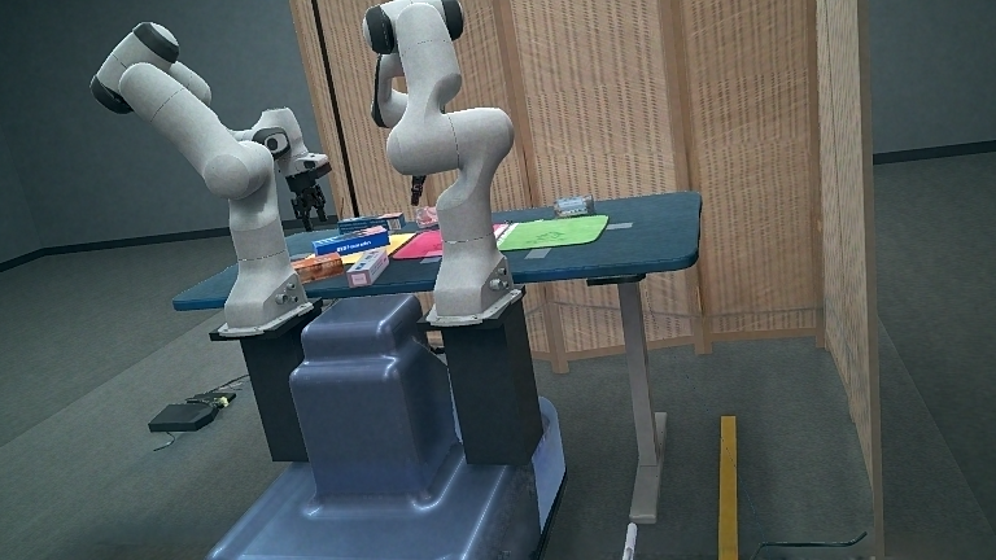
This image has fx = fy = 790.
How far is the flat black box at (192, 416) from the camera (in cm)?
336.7
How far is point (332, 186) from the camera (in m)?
3.416
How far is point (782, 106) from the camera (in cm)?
269.2
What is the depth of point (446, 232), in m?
1.596
